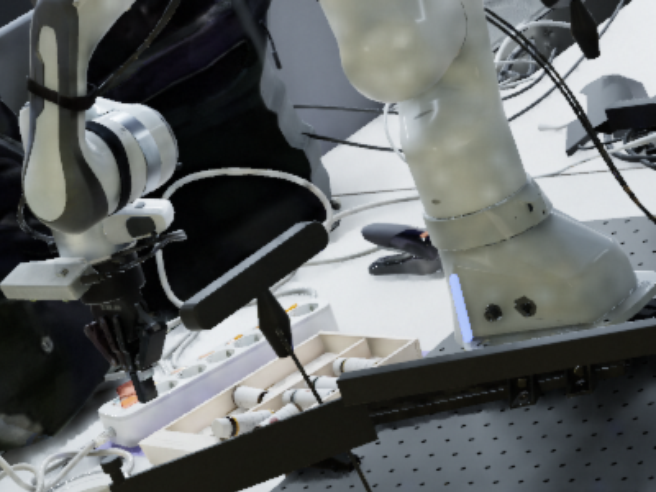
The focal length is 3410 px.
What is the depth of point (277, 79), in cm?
465.7
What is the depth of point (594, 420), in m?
3.330
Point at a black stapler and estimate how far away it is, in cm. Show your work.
Position in the image: (409, 245)
Opposite edges: (401, 225), (401, 273)
Apparent span = 273 - 225 = 48 px
Actual span ≈ 6.1 cm
Depth = focal length · actual span / apparent span = 3410 · 6.1 / 48 = 433.4 cm
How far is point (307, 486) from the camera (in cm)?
344.8
